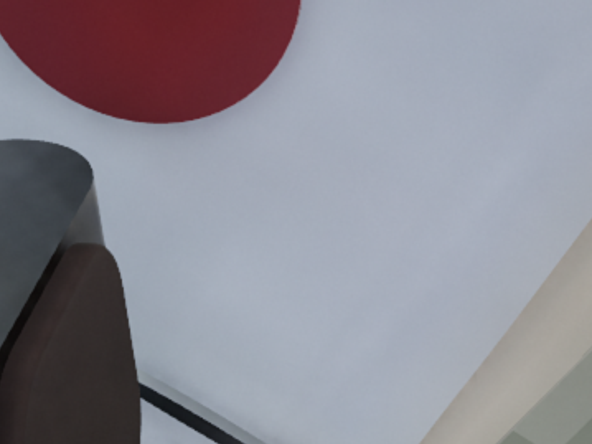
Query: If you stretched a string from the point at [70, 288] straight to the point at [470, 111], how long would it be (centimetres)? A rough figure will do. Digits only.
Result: 25
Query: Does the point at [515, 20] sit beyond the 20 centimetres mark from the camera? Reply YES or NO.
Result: YES
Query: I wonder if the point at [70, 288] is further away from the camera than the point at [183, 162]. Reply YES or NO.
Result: NO
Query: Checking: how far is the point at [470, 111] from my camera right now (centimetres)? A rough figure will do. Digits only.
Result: 36
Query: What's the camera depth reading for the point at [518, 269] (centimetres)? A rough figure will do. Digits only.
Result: 38
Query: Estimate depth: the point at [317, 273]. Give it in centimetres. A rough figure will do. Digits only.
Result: 39
